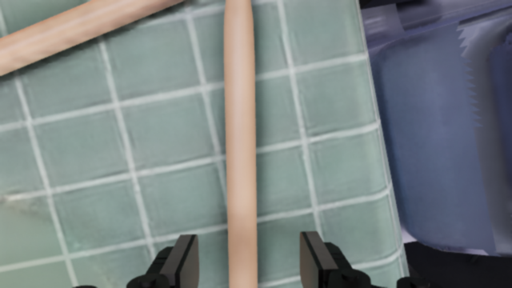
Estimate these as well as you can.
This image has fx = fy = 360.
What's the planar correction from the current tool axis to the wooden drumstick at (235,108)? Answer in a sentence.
It's 0.7 centimeters left and 6.1 centimeters up in the gripper's frame.

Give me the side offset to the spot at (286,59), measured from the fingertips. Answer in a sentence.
The lateral move that lines the hand up with the spot at (286,59) is 2.0 centimeters right.

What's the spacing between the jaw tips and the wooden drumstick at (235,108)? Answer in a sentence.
The separation between the fingertips and the wooden drumstick at (235,108) measures 7.3 centimeters.

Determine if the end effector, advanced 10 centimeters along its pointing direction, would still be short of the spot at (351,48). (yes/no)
No

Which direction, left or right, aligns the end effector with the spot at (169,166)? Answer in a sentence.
The lateral correction needed for the spot at (169,166) is to the left.

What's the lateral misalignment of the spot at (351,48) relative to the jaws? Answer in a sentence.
The lateral shift required before the jaws line up with the spot at (351,48) is 5.5 centimeters right.

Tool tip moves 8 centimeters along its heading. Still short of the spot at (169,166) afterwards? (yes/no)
No

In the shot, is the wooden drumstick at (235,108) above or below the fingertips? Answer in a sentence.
In the shot, the wooden drumstick at (235,108) is above the fingertips.

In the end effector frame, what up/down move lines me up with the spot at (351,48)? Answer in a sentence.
From the hand camera's perspective, the spot at (351,48) is offset from the gripper centerline by 9.3 centimeters up.

